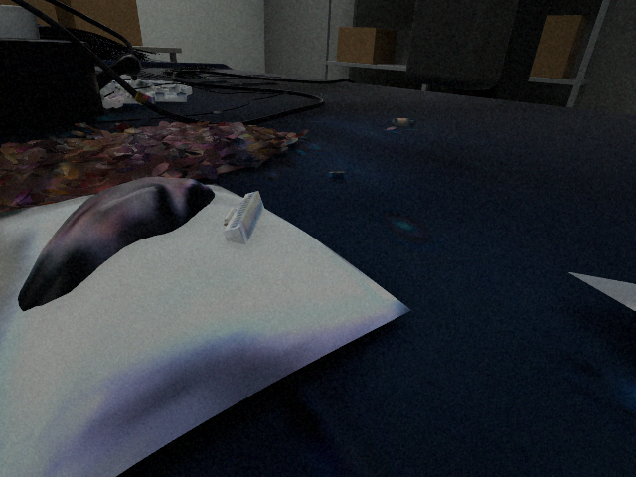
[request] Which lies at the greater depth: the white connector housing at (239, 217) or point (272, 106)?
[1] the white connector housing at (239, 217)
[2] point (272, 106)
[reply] [2] point (272, 106)
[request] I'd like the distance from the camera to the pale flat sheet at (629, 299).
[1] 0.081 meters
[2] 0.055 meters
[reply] [1] 0.081 meters
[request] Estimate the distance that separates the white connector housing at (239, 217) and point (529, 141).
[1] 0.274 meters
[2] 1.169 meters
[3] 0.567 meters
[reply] [1] 0.274 meters
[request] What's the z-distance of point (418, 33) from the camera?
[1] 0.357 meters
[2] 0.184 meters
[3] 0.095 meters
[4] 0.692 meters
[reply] [4] 0.692 meters
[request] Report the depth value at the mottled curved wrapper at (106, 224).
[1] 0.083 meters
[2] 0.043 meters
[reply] [1] 0.083 meters
